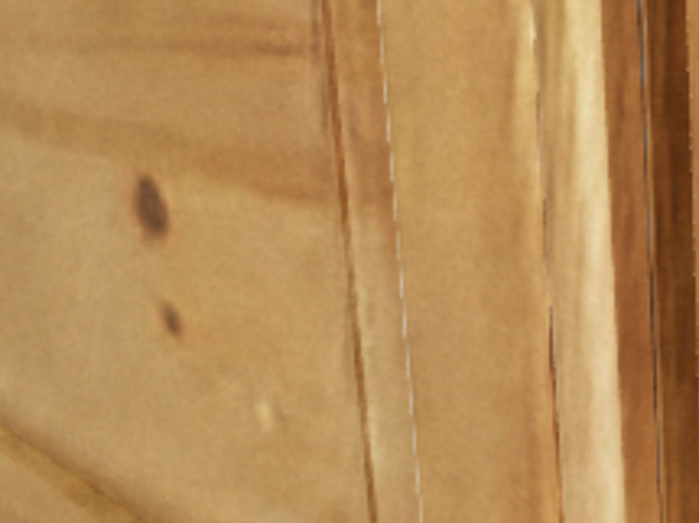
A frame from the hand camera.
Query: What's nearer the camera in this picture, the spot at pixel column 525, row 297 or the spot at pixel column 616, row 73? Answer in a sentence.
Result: When the spot at pixel column 525, row 297 and the spot at pixel column 616, row 73 are compared by distance to the camera, the closer is the spot at pixel column 616, row 73.
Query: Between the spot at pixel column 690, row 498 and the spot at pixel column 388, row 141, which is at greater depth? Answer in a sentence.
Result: Ranking the spot at pixel column 690, row 498 and the spot at pixel column 388, row 141 by depth, the farther comes out as the spot at pixel column 388, row 141.
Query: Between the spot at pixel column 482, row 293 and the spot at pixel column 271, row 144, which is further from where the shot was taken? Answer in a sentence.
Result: From the camera's viewpoint, the farther of the spot at pixel column 271, row 144 and the spot at pixel column 482, row 293 is the spot at pixel column 271, row 144.
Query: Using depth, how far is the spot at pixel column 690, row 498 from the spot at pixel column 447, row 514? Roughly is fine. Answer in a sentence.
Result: From the spot at pixel column 690, row 498 to the spot at pixel column 447, row 514 it is 0.07 meters.
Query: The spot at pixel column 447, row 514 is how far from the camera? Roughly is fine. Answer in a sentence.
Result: The spot at pixel column 447, row 514 lies at roughly 0.34 meters from the camera.
